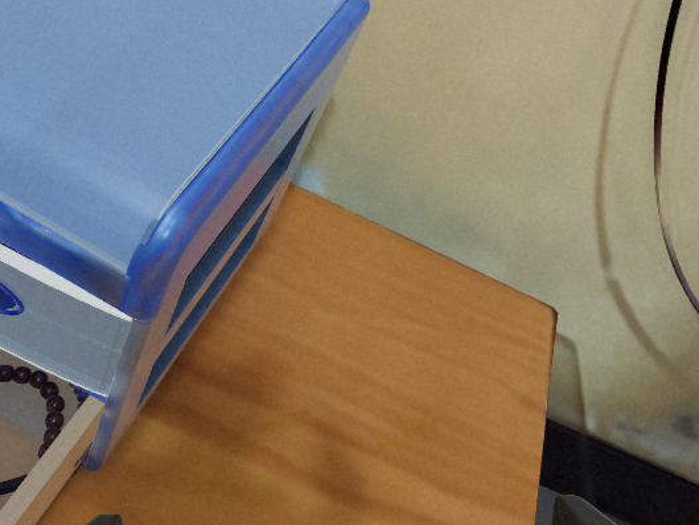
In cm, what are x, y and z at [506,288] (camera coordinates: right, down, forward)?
(9.8, 1.6, 52.0)

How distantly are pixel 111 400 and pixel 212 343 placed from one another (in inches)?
4.36

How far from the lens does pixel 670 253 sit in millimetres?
476

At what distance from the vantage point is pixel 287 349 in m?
0.432

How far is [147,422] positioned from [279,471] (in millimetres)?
65

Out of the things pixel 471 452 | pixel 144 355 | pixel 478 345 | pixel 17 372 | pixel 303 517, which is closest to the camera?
pixel 144 355

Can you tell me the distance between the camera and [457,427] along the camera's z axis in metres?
0.442

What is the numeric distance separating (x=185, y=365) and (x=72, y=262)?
152mm

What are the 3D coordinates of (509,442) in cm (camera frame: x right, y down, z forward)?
(8.6, 9.7, 44.9)

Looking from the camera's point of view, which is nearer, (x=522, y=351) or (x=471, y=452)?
(x=471, y=452)

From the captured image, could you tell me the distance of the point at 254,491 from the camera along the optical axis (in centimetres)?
37.9

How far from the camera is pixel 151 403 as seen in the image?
15.18 inches

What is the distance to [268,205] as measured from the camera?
1.380 ft

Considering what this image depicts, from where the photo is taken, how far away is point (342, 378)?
434mm

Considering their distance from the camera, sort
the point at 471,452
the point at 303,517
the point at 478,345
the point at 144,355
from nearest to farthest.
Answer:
the point at 144,355, the point at 303,517, the point at 471,452, the point at 478,345

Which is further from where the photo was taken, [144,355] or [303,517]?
[303,517]

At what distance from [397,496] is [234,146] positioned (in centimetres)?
20.9

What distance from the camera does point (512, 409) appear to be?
0.463m

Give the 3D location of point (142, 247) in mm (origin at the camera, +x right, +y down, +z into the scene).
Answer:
(-62, -4, 248)

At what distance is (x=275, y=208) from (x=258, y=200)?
7.4cm

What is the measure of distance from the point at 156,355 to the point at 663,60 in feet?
0.914

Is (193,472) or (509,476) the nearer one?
(193,472)

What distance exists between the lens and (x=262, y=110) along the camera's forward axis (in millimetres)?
291
